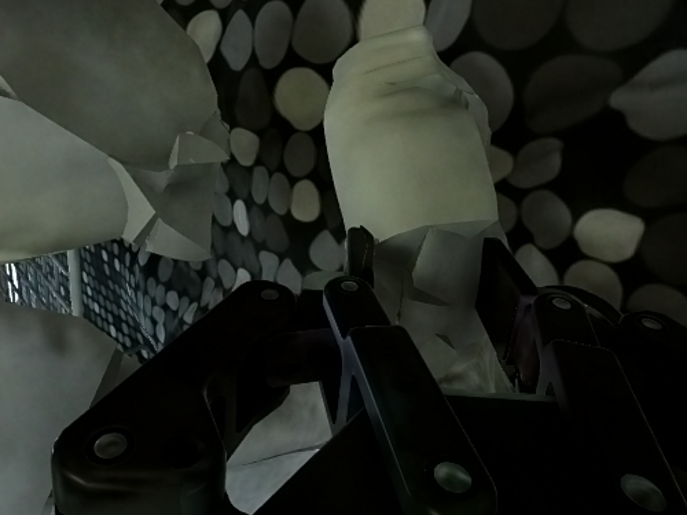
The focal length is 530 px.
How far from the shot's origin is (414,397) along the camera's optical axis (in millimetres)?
88

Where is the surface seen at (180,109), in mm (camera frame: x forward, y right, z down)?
(173, -56, -52)

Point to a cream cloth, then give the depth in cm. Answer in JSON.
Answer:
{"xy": [29, 41], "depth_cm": 13.0}

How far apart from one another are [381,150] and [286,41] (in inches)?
7.85

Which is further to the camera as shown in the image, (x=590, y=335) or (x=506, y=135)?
(x=506, y=135)

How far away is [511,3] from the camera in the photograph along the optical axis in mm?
229

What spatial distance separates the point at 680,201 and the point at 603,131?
1.59 inches

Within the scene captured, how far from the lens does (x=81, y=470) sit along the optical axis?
0.076 meters

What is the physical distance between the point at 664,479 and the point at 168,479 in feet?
0.221

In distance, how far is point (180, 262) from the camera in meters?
0.552

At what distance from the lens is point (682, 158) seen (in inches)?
7.89

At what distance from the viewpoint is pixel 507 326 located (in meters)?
0.143

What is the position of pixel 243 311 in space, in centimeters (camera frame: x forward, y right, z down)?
(11.3, -2.1, 1.0)

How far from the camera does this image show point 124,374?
0.115 meters

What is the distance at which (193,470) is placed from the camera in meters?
0.078

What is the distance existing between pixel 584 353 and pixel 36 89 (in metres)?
0.144
